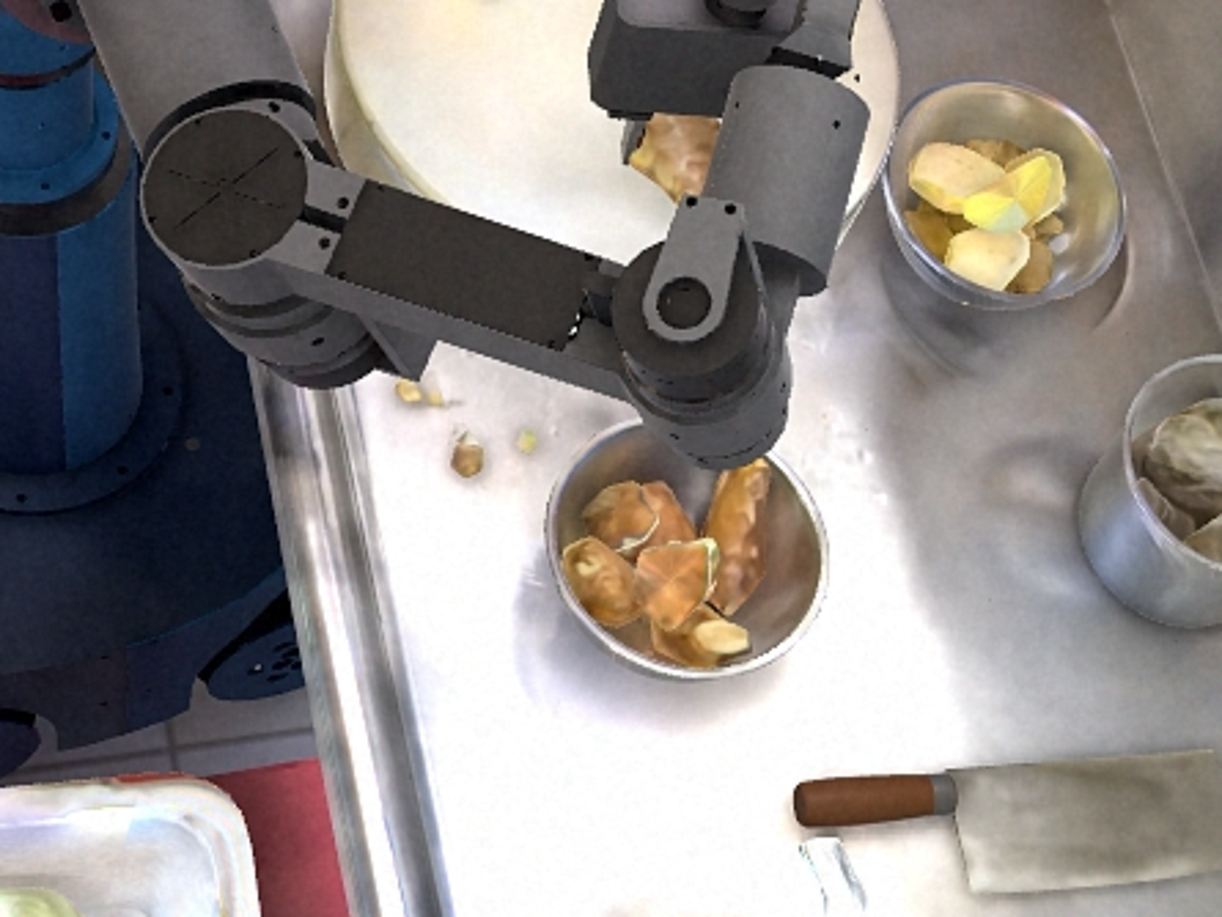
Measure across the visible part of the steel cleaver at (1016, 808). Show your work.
Actual size ≈ 8.3 cm
Endpoints: (1013, 763), (1023, 892)
Apparent size = sqrt((1023 - 1013)^2 + (892 - 763)^2) = 129 px
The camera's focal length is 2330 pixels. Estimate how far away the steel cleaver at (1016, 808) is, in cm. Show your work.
Depth = focal length * actual size / apparent size = 2330 * 8.3 / 129 = 149.9 cm
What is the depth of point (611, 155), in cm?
149.1
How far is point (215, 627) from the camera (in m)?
2.002
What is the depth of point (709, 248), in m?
1.011
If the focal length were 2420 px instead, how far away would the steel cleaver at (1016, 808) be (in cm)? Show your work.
Depth = focal length * actual size / apparent size = 2420 * 8.3 / 129 = 155.7 cm
